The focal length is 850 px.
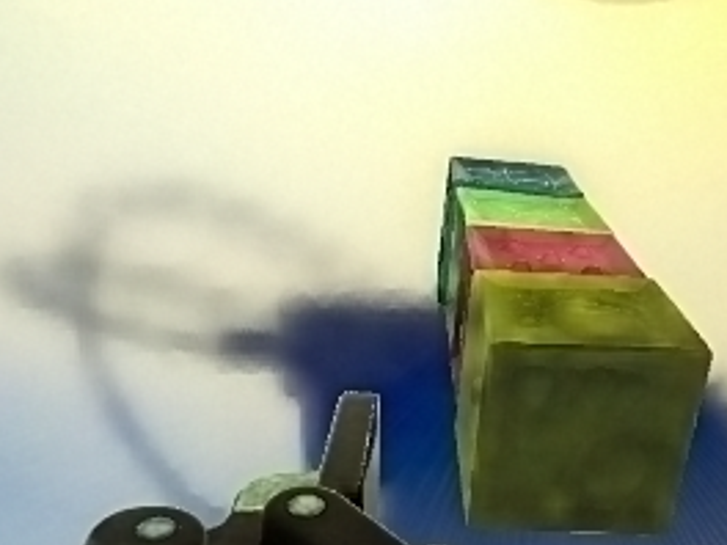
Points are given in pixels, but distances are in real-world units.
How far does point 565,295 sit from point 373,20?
0.194 metres

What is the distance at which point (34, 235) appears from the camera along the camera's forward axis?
0.426 metres

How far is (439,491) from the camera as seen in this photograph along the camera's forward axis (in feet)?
1.495

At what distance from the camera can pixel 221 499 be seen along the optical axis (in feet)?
1.531

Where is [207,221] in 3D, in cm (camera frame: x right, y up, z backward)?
(-7.2, 2.2, -41.7)

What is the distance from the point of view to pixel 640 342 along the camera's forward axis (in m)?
0.207

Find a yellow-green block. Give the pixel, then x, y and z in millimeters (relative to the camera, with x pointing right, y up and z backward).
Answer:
(596, 405), at (58, -34, -203)

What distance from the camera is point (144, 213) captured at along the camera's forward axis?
418 millimetres

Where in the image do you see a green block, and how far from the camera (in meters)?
[563, 218], 0.317 meters

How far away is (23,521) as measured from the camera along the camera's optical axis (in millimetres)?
480

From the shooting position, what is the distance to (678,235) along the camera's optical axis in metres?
0.401

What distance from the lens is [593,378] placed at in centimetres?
20.2

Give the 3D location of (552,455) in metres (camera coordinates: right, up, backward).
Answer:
(0.049, -0.047, -0.210)
